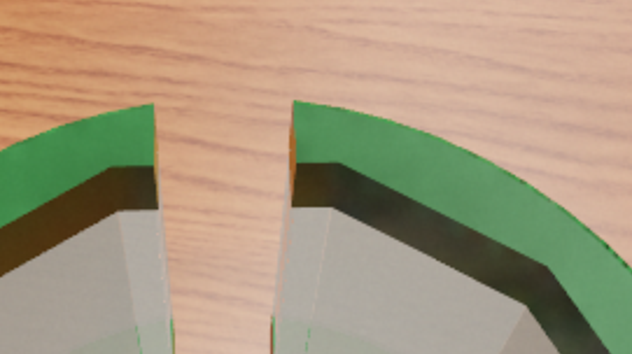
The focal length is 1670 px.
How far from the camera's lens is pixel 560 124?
0.44 m

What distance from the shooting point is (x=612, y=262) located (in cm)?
6.4

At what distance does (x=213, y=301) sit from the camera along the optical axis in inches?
16.50

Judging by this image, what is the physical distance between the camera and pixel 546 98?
1.456 ft

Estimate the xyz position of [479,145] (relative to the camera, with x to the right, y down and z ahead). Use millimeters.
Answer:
(42, -8, 438)

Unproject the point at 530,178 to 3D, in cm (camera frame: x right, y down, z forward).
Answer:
(5.5, 0.0, 43.6)

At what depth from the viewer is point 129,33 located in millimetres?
442

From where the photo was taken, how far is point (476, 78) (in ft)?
1.46

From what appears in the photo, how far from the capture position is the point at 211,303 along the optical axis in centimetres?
41.9

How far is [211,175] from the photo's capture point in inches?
16.94

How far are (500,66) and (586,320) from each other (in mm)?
387

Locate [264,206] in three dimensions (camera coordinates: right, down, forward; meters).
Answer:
(-0.013, 0.007, 0.428)

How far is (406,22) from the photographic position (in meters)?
0.45
